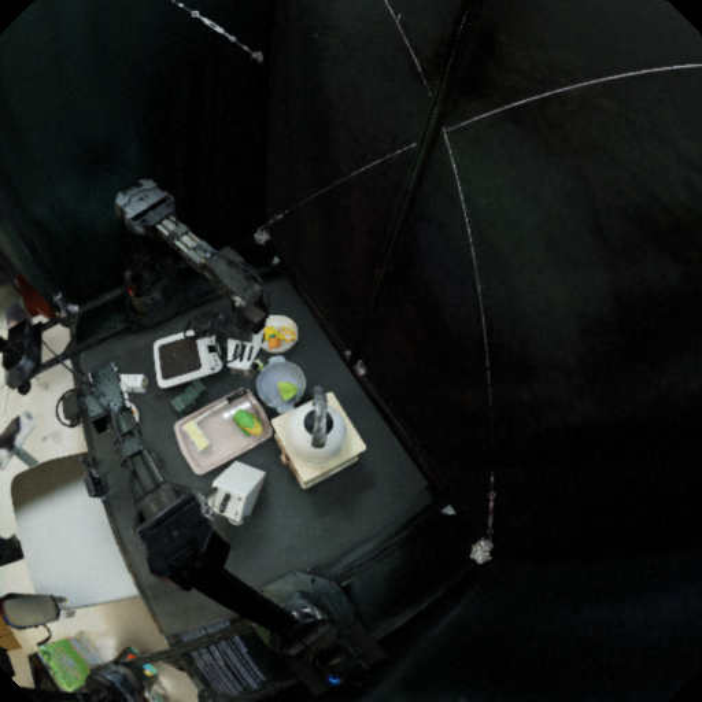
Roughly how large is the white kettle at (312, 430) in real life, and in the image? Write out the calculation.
Actual span ≈ 11.9 cm
Edge pixels: (289, 447), (339, 412)
Span in the image = √((339 - 289)² + (447 - 412)²) = 61 px
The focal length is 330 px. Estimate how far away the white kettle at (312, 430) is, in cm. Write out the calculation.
Distance from the camera = focal length · actual span / span in the image = 330 · 11.9 / 61 = 64.4 cm
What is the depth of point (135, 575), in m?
0.496
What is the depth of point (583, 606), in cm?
24.5
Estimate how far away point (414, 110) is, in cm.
36.7
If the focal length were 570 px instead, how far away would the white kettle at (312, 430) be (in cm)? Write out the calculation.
Distance from the camera = focal length · actual span / span in the image = 570 · 11.9 / 61 = 111.2 cm
